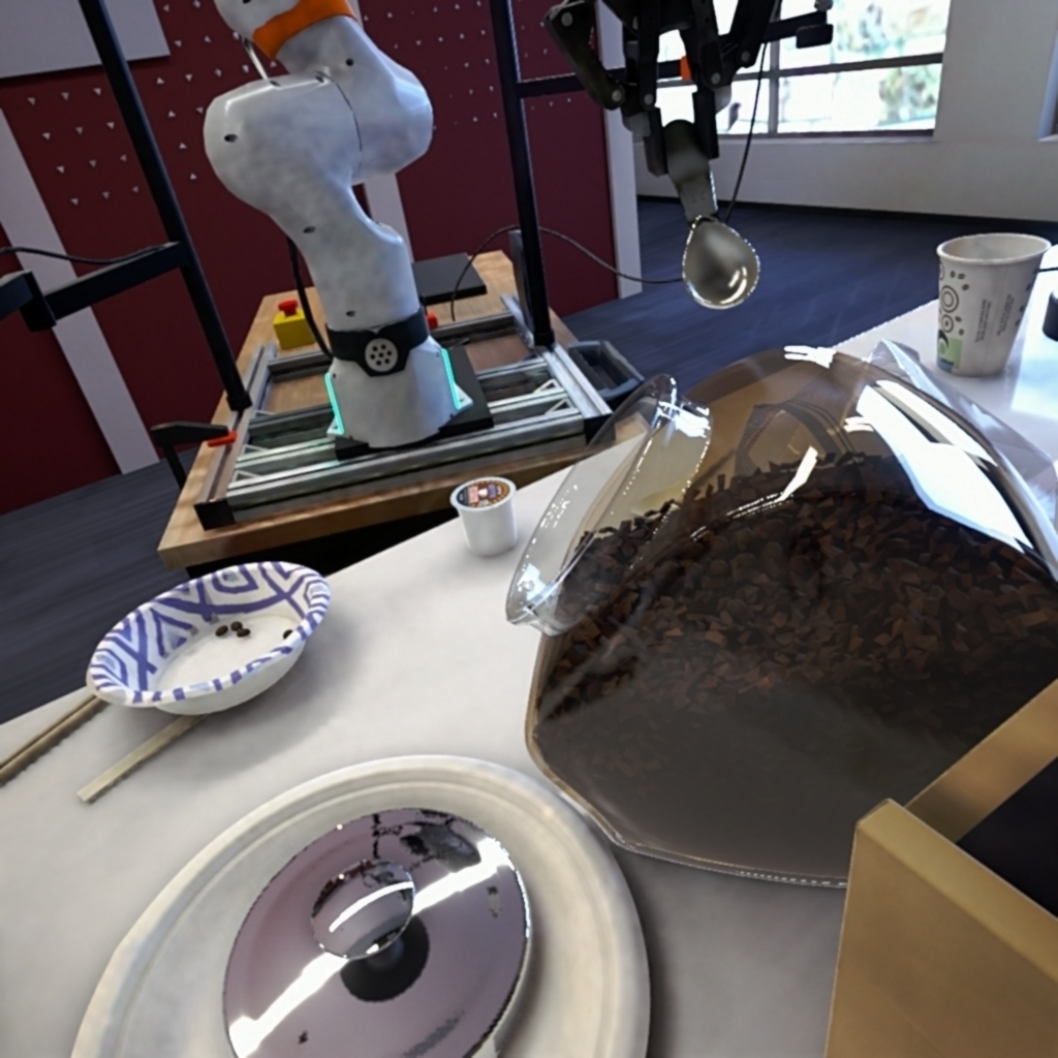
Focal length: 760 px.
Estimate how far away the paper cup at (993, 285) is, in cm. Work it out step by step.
Real size ≈ 13.3 cm
Endpoints: (993, 376), (994, 233)
Apparent size = √((994 - 993)² + (376 - 233)²) = 143 px
Distance from the camera = focal length · real size / apparent size = 760 · 13.3 / 143 = 70.7 cm
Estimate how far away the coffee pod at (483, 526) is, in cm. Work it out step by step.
Real size ≈ 6.0 cm
Endpoints: (482, 478), (484, 554)
Apparent size = √((484 - 482)² + (554 - 478)²) = 76 px
Distance from the camera = focal length · real size / apparent size = 760 · 6.0 / 76 = 60.0 cm
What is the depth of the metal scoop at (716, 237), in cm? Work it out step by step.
Real size ≈ 9.4 cm
Endpoints: (705, 152), (725, 307)
Apparent size = √((725 - 705)² + (307 - 152)²) = 156 px
Distance from the camera = focal length · real size / apparent size = 760 · 9.4 / 156 = 45.8 cm
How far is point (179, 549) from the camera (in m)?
0.878
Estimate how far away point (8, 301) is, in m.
0.729
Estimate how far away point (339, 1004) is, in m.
0.291
